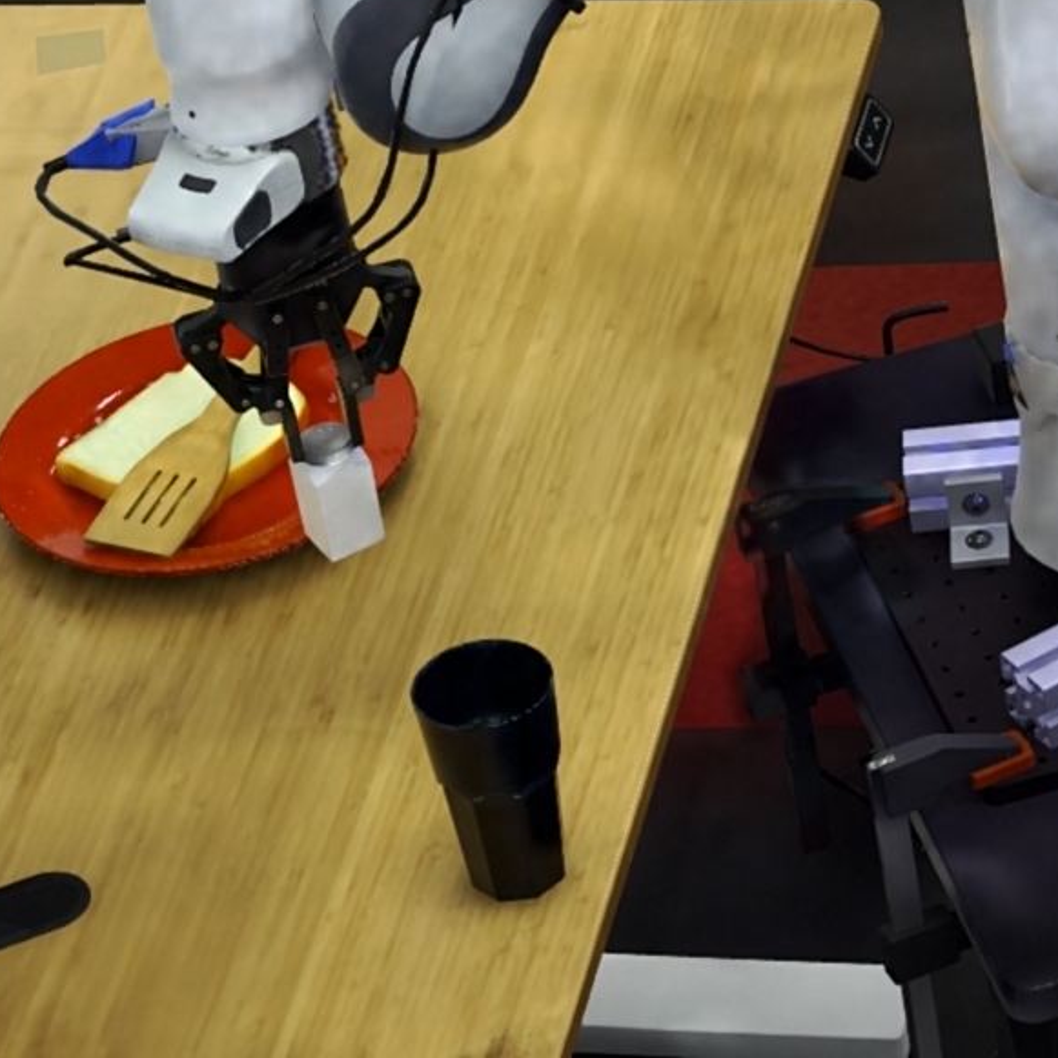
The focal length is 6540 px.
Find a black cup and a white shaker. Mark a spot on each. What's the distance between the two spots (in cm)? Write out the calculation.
Black cup: at (514, 714), depth ≈ 352.2 cm
White shaker: at (350, 483), depth ≈ 357.3 cm
Gap in the image plane ≈ 15.3 cm
Depth gap = 357.3 − 352.2 = 5.1 cm
Straight-line distance = √(gap in the image plane² + depth gap²) = √(15.3² + 5.1²) = 16.1 cm
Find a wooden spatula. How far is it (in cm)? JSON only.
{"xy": [203, 463], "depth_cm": 385.0}
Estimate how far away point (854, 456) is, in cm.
396.0
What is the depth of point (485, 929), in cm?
350.9
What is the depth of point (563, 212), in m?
4.057
